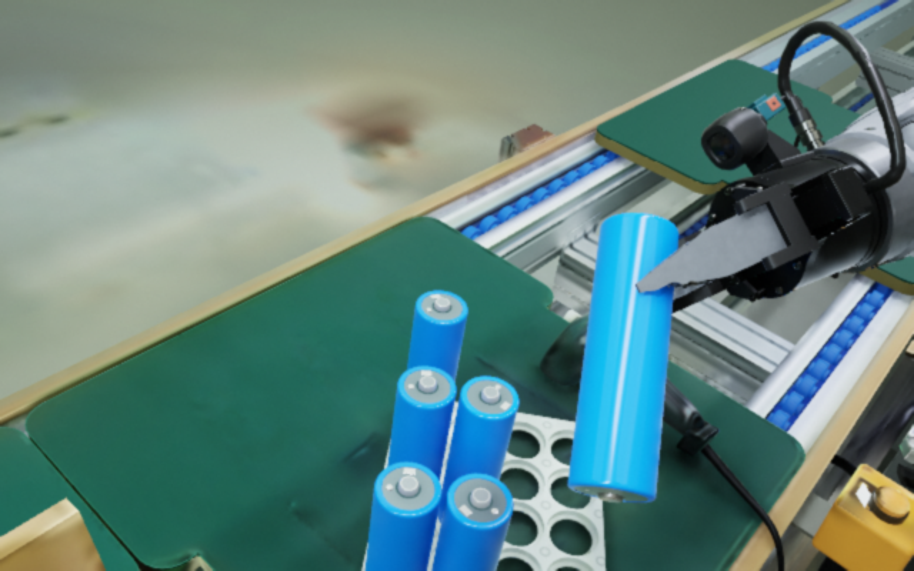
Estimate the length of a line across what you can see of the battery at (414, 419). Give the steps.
Physical size: about 3.8 cm
Endpoints: (394, 415), (449, 426)
Size in pixels = sqrt((449 - 394)^2 + (426 - 415)^2) = 56 px
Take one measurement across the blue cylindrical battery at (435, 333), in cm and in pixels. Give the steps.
Physical size: about 3.8 cm
Endpoints: (412, 329), (462, 338)
Size in pixels = sqrt((462 - 412)^2 + (338 - 329)^2) = 51 px
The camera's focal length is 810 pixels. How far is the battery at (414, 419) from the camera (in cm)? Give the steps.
Distance from the camera = focal length * physical size / size in pixels = 810 * 3.8 / 56 = 55.0 cm
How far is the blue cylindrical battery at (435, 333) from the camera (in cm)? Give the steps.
Distance from the camera = focal length * physical size / size in pixels = 810 * 3.8 / 51 = 60.4 cm
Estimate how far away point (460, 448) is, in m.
0.555
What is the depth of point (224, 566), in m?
0.582
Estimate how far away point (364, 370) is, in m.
0.754
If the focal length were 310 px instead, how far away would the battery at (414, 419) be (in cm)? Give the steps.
Distance from the camera = focal length * physical size / size in pixels = 310 * 3.8 / 56 = 21.0 cm
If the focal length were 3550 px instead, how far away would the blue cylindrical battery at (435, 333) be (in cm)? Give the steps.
Distance from the camera = focal length * physical size / size in pixels = 3550 * 3.8 / 51 = 264.5 cm
